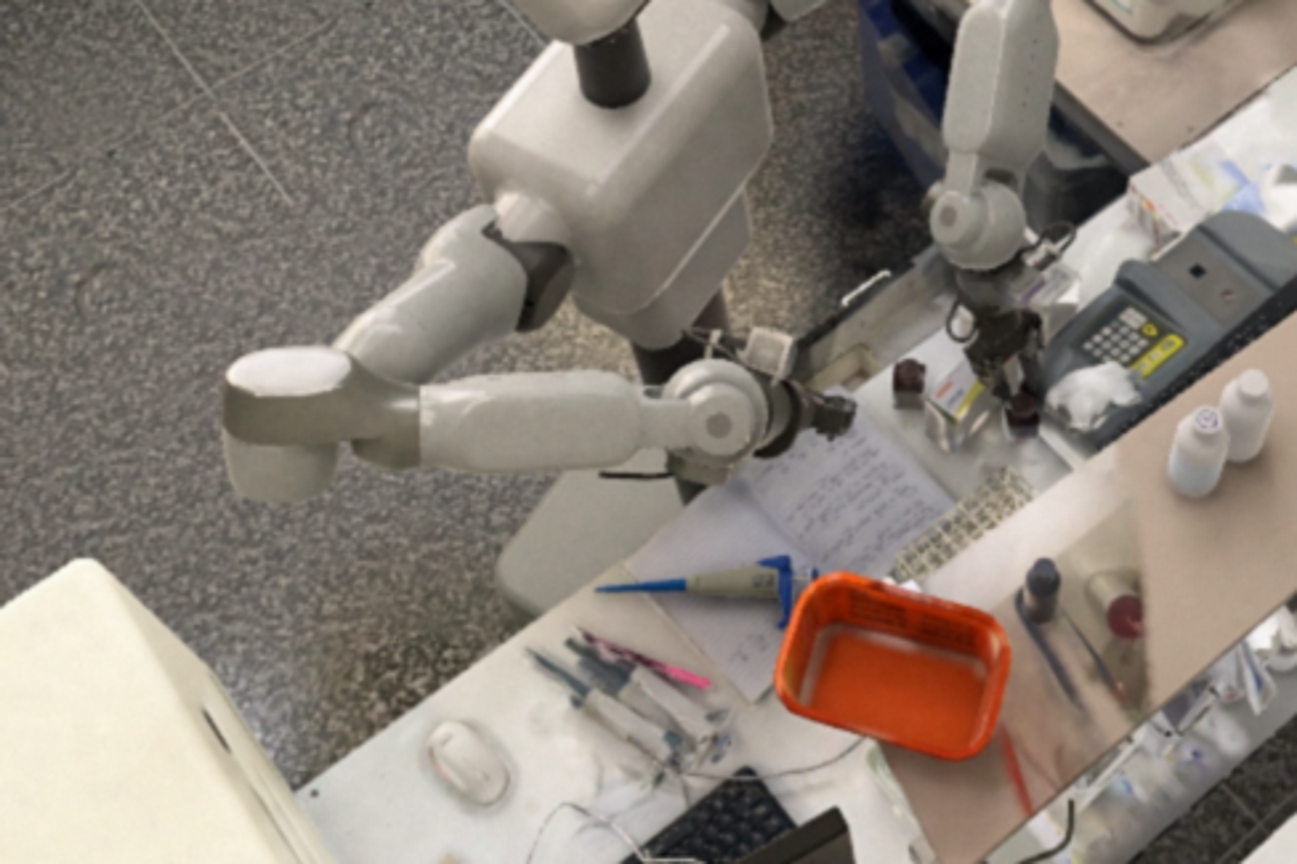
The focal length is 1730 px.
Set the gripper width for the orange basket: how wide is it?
0.4 ft
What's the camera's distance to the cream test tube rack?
6.5 ft
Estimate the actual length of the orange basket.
0.6 ft
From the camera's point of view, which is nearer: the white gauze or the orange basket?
The orange basket
